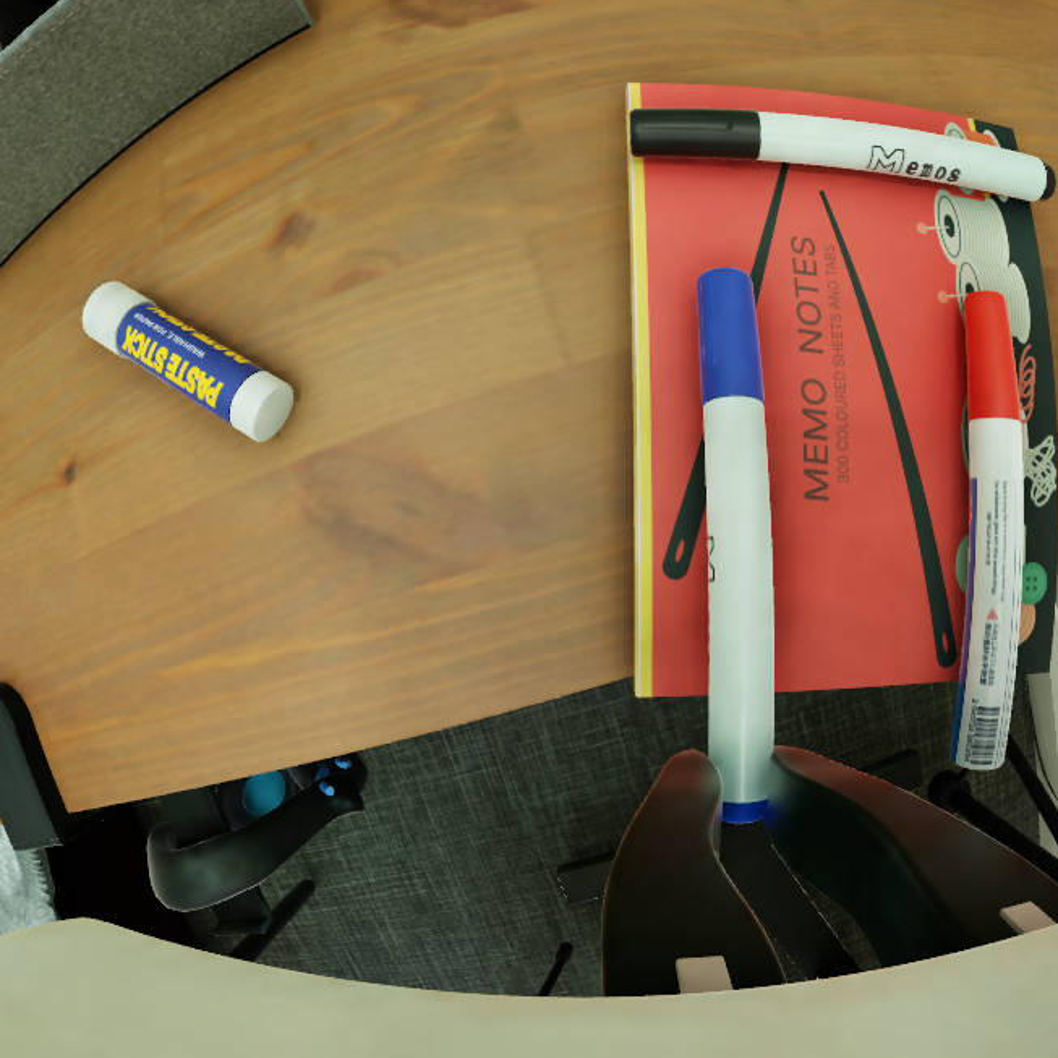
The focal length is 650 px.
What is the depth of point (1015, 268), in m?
0.152
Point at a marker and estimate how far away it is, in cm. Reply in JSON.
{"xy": [867, 143], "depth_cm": 13.7}
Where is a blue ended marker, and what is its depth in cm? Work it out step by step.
Position in the image: (746, 726)
Edge pixels: (737, 397), (743, 822)
Span in the image = √((743 - 737)² + (822 - 397)²) = 425 px
Actual span ≈ 9.5 cm
Depth = focal length · actual span / span in the image = 650 · 9.5 / 425 = 14.5 cm
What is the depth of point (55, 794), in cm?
17.5
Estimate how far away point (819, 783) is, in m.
0.113
